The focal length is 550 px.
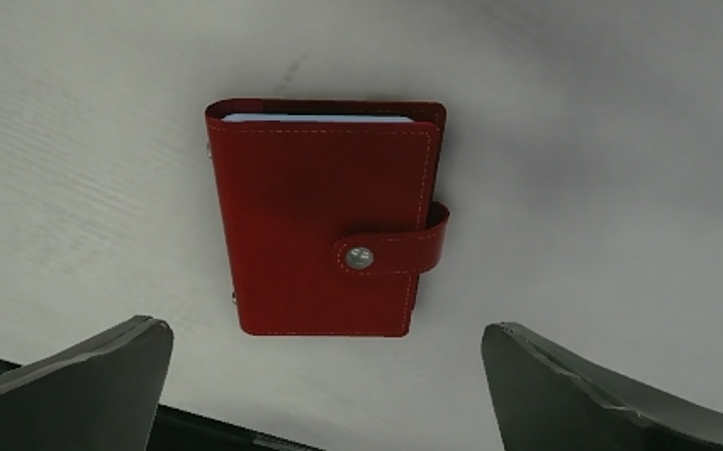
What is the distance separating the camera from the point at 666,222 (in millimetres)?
219

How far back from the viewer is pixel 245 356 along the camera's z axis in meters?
0.271

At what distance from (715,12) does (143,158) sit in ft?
0.615

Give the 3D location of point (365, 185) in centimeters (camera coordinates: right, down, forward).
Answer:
(0.1, -1.3, 18.3)

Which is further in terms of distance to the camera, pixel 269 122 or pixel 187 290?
pixel 187 290

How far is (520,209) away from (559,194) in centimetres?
1.5

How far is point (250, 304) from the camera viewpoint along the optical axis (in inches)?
8.67

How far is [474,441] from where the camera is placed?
330 mm

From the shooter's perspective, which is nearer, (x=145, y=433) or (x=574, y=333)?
(x=145, y=433)

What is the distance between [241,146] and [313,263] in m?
0.056

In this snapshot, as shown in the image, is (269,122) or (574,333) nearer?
(269,122)

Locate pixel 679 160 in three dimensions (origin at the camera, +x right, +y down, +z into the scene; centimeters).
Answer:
(11.2, -2.3, 19.9)

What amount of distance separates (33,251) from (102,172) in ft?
0.190

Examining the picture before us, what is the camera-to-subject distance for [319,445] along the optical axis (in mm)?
331

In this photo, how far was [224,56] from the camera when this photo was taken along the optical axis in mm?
169

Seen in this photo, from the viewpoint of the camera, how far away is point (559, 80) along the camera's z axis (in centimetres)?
17.8

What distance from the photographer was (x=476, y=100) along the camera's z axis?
18.2 cm
